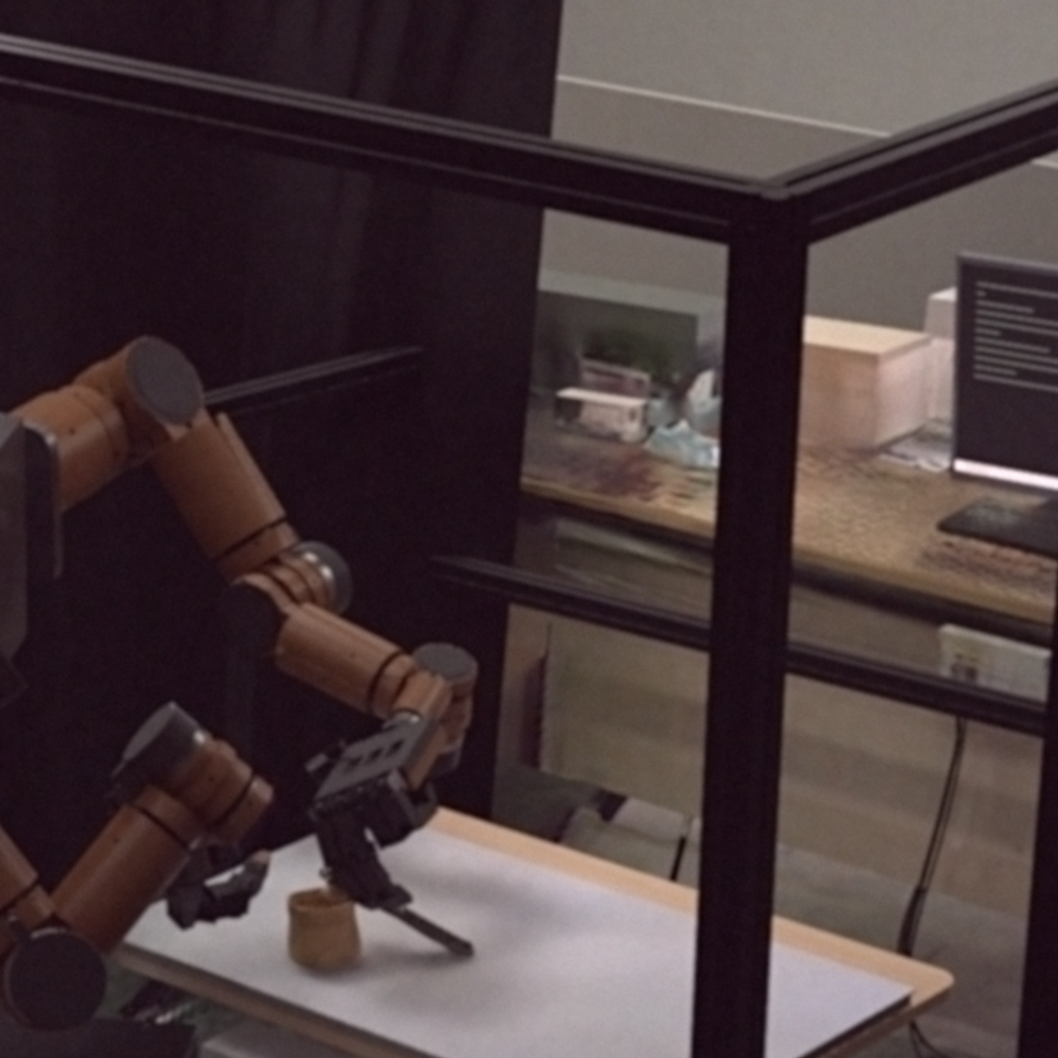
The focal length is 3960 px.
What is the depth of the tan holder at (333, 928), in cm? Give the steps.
Real span ≈ 7.9 cm
Edge pixels: (288, 925), (358, 925)
Apparent span = 358 - 288 = 70 px
Distance = focal length * real span / apparent span = 3960 * 7.9 / 70 = 446.9 cm
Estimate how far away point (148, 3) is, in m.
5.47
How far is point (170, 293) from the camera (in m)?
5.78
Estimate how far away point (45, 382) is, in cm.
555.4
